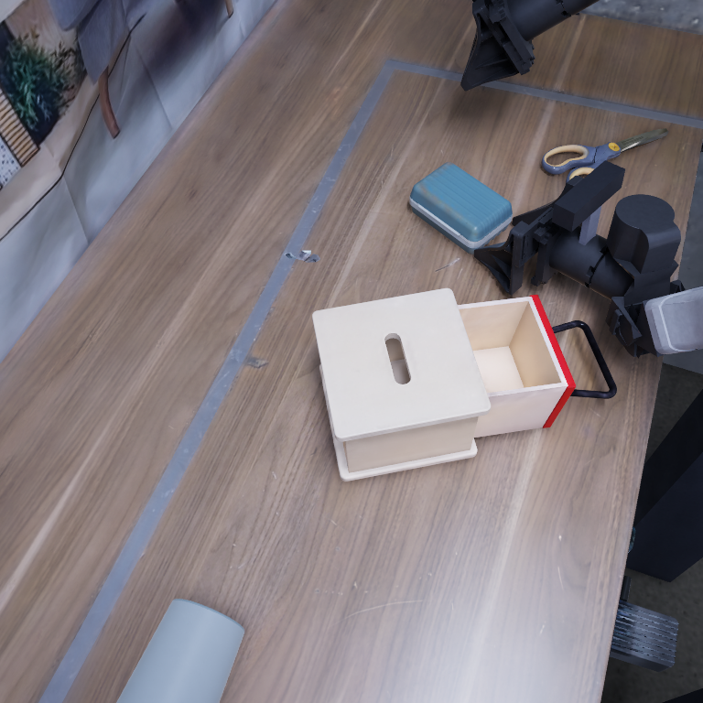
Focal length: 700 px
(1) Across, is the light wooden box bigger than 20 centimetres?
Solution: No
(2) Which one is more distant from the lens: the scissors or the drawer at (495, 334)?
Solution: The scissors
